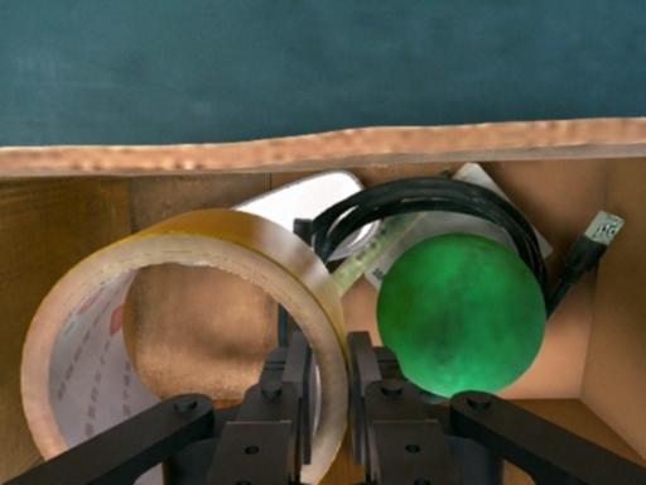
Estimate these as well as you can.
Query: How much space is there between your fingertips and the green ball? (Unit: centimeters) Reply in plain English.
Result: I'd put it at 5.0 centimetres.
Query: Find the gripper displacement, left-right and up-down in the camera view, that aligns it with the black usb cable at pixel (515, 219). (Unit: centimeters) Reply in plain English.
Result: It needs 7.8 centimetres to the right and 3.6 centimetres up.
Query: Let me know the depth of the black usb cable. (Unit: centimeters) Reply in plain English.
Result: Depth: 21.7 centimetres.
